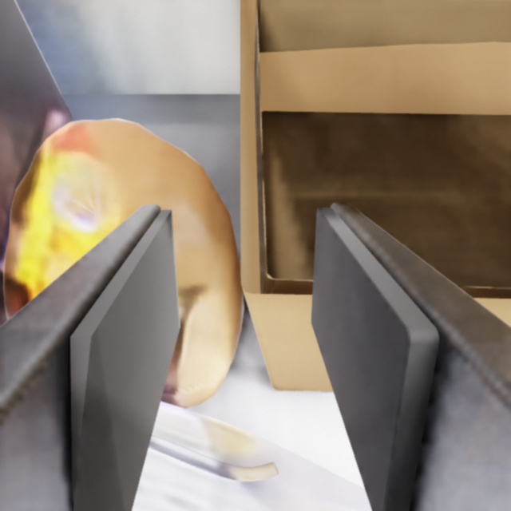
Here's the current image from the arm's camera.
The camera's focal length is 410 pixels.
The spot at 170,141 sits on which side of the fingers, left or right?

Left.

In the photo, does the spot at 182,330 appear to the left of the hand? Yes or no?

Yes.

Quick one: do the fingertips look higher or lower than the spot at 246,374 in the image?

Higher.

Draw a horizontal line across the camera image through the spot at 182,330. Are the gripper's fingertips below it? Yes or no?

No.

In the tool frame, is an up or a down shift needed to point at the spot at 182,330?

Down.

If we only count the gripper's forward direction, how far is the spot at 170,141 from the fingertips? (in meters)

0.180 meters.

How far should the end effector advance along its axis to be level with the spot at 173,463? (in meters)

0.029 meters.

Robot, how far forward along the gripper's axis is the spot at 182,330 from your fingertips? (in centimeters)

5.4 centimeters.

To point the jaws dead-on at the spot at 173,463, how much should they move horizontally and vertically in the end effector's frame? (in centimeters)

Left by 2.7 centimeters; down by 8.8 centimeters.

